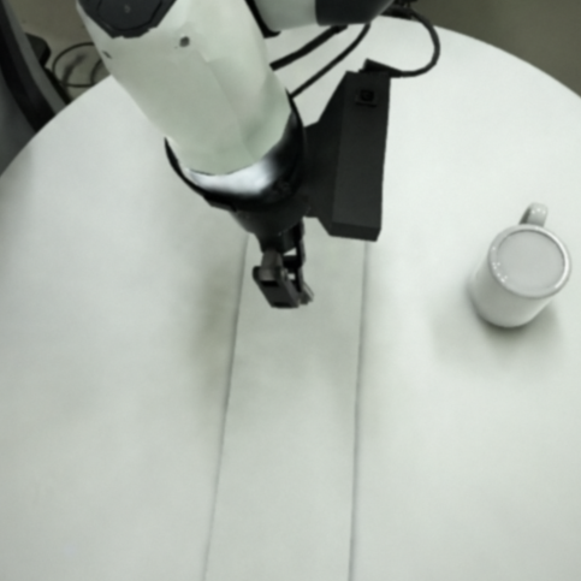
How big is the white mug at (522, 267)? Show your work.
Physical span ≈ 12.0 cm
Edge pixels: (478, 312), (556, 234)
Span in the image = sqrt((556 - 478)^2 + (312 - 234)^2) = 110 px
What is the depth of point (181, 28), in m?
0.299
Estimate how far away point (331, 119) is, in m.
0.444
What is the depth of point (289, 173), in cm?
42.5
